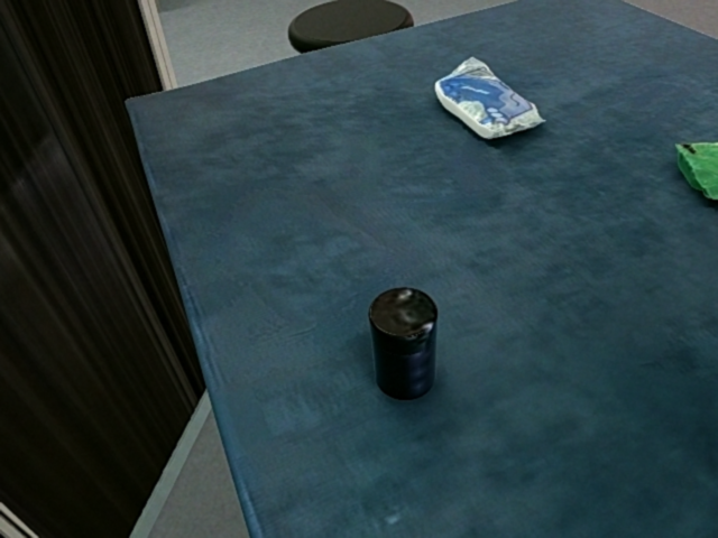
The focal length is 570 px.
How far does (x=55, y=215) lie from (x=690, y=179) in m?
0.69

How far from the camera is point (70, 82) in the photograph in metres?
0.71

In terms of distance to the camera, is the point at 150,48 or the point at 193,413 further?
the point at 193,413

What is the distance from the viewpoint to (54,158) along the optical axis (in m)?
0.70

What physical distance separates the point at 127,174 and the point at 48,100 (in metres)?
0.17

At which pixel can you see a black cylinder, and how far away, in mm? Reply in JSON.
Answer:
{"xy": [416, 368], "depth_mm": 303}

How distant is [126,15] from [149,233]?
12.48 inches

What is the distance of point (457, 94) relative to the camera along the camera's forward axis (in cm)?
53.1

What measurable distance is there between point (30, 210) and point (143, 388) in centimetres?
37.8

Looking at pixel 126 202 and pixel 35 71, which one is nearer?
pixel 35 71

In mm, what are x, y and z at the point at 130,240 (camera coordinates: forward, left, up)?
(862, 344, 43)

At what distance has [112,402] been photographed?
34.08 inches

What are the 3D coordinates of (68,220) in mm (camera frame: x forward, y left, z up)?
(733, 371, 62)

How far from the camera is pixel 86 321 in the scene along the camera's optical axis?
79.0cm

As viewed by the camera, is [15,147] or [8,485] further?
[8,485]

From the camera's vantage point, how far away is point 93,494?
846 mm

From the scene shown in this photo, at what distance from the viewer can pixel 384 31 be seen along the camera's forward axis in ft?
4.60

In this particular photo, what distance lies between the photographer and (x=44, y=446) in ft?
2.42
